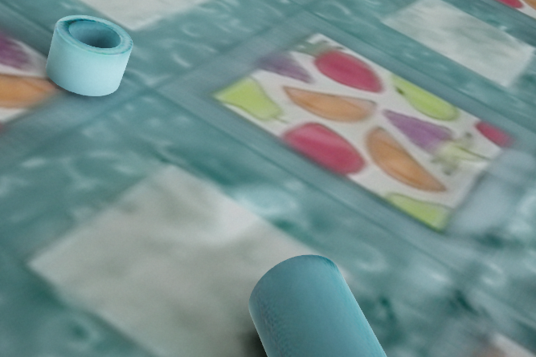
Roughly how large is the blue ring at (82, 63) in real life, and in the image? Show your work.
Physical size ≈ 2.1 cm
Opposite edges: (50, 46), (125, 65)
Size in pixels = √((125 - 50)² + (65 - 46)²) = 77 px
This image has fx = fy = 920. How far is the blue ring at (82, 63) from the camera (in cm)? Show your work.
Distance from the camera = focal length × physical size / size in pixels = 920 × 2.1 / 77 = 25.1 cm
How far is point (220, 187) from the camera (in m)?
0.238
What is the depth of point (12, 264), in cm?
19.1
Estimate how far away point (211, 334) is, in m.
0.193
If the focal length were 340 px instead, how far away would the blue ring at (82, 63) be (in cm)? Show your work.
Distance from the camera = focal length × physical size / size in pixels = 340 × 2.1 / 77 = 9.3 cm
